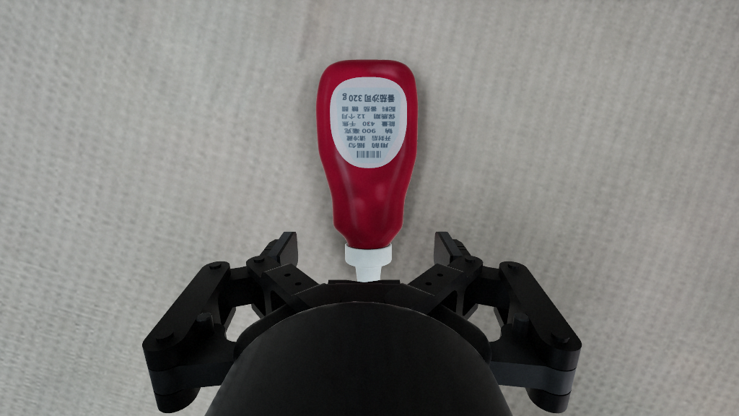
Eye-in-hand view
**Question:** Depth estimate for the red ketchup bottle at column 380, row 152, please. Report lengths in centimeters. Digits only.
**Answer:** 23.3

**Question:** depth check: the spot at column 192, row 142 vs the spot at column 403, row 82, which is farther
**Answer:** spot at column 192, row 142

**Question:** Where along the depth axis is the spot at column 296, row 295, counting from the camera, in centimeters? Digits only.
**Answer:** 10.9

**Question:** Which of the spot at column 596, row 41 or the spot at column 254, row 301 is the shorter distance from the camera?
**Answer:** spot at column 254, row 301

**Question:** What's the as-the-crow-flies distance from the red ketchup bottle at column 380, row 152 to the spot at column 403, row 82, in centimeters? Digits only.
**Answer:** 5.3

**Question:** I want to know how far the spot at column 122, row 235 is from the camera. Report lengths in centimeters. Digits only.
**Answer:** 28.8

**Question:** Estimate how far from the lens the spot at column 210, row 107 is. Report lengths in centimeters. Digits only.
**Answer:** 27.3

